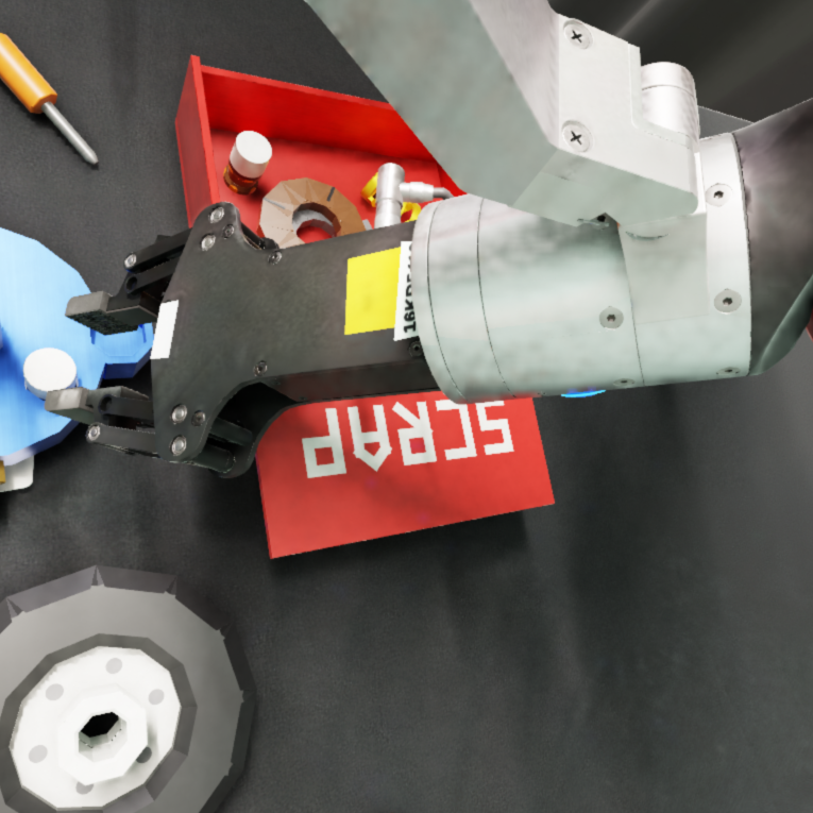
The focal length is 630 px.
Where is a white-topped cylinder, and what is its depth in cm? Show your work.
Location: (247, 145)
Endpoints: (233, 191), (260, 134)
Span in pixels = √((260 - 233)² + (191 - 134)²) = 63 px
Actual span ≈ 3.4 cm
Distance from the camera = focal length · actual span / span in pixels = 630 · 3.4 / 63 = 34.0 cm
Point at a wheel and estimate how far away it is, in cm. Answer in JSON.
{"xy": [9, 714], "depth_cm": 22.3}
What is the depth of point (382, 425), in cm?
29.6
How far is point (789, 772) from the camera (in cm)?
45.1
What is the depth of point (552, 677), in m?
0.371
